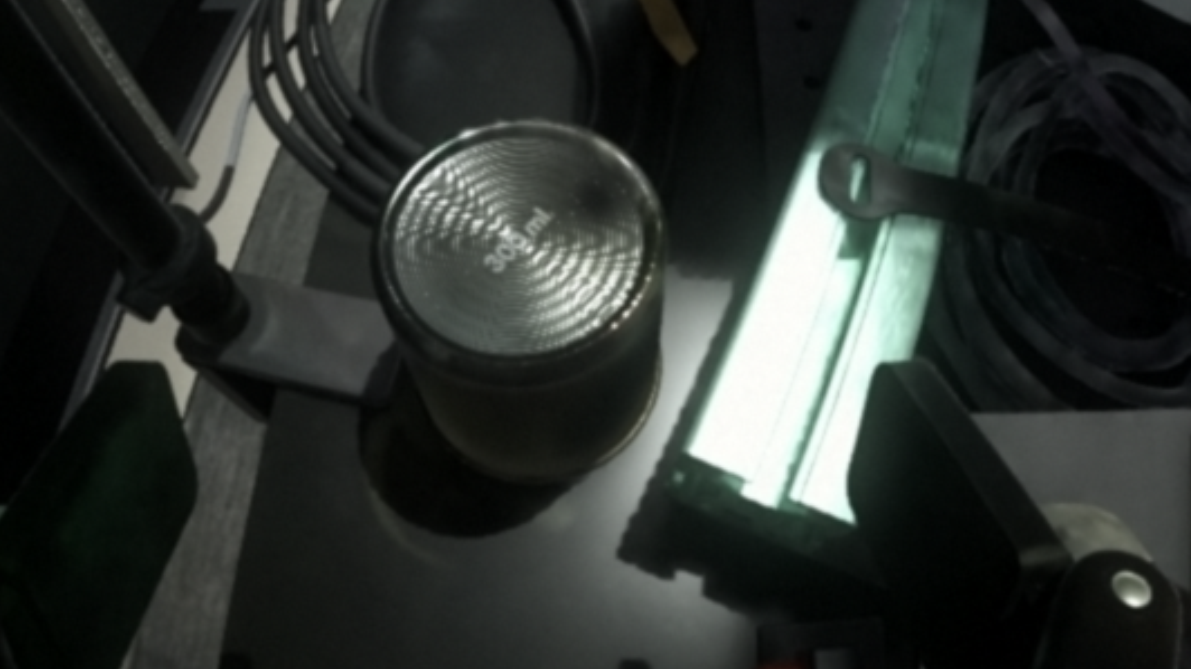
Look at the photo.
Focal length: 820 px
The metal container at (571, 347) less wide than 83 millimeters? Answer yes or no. yes
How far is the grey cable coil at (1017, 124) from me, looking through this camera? 199 millimeters
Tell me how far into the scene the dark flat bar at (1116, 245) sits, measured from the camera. 169 millimeters
